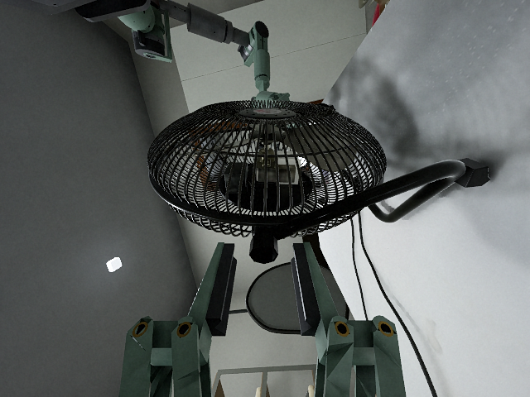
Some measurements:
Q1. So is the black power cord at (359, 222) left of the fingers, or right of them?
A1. right

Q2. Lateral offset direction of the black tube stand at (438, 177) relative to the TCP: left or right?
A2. right

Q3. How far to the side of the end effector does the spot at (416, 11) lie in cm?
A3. 13.1 right

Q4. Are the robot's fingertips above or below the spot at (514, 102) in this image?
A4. below

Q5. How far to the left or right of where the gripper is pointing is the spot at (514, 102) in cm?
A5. 14.2 right

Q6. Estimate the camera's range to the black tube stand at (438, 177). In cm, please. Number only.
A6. 11.5

